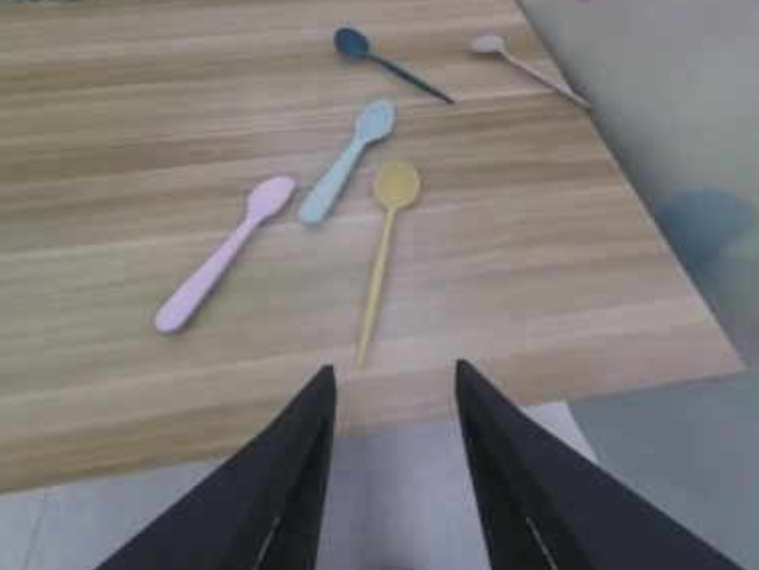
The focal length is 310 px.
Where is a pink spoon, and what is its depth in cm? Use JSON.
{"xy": [191, 290], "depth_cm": 22.9}
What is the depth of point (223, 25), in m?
0.419
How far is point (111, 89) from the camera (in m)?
0.354
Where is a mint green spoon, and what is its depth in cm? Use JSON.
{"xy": [316, 207], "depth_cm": 26.3}
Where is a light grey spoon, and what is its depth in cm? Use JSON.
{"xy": [480, 47], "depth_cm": 37.4}
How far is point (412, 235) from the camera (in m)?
0.262
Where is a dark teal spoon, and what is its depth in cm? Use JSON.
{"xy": [342, 41], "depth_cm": 38.1}
